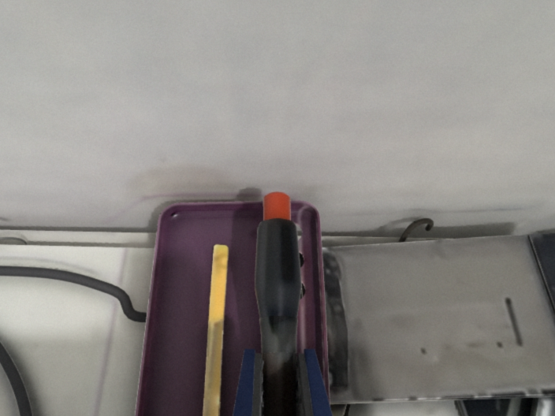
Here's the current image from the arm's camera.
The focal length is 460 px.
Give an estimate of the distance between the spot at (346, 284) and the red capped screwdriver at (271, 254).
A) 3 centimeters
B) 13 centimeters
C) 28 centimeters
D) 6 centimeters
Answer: D
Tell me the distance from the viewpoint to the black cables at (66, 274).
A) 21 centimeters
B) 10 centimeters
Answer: A
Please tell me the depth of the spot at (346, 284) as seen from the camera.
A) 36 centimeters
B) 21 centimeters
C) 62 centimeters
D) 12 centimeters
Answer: B
